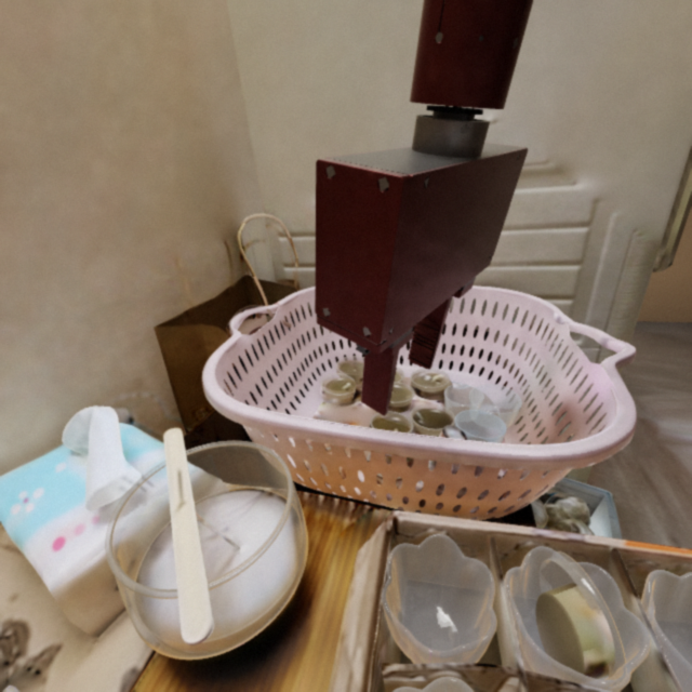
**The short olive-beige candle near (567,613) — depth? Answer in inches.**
roughly 6.1 inches

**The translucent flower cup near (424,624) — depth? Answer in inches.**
roughly 7.5 inches

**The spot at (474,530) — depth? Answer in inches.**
roughly 7.5 inches

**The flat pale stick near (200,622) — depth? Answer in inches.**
roughly 5.0 inches

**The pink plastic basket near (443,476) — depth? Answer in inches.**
roughly 8.3 inches

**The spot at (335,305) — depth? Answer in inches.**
roughly 7.0 inches

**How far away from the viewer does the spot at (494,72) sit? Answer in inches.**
roughly 5.9 inches

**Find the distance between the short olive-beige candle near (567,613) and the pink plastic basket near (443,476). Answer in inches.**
roughly 3.1 inches

